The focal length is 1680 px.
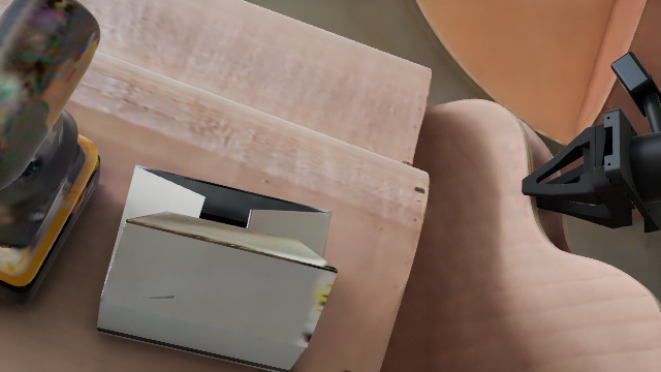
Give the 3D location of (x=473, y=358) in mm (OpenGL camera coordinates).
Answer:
(118, -142, -1385)

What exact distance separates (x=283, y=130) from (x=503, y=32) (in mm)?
1319

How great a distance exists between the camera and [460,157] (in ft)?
5.023

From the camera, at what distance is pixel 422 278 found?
148.6cm

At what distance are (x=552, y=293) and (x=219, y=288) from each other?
1.403 feet

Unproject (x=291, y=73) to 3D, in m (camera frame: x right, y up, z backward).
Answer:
(-0.033, 0.095, -1.421)

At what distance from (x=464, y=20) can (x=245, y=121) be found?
131.9cm

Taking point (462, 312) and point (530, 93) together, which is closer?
point (462, 312)

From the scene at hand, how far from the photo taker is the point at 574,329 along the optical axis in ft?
4.306

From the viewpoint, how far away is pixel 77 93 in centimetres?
116.9

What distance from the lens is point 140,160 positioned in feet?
3.768

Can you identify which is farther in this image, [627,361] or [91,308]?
[627,361]

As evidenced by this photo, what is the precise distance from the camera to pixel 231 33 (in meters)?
1.433

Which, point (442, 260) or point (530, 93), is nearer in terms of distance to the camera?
point (442, 260)

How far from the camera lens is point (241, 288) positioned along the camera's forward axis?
0.998m

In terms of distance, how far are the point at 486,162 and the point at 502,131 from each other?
0.032 meters

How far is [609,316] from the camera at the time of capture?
129.0 cm
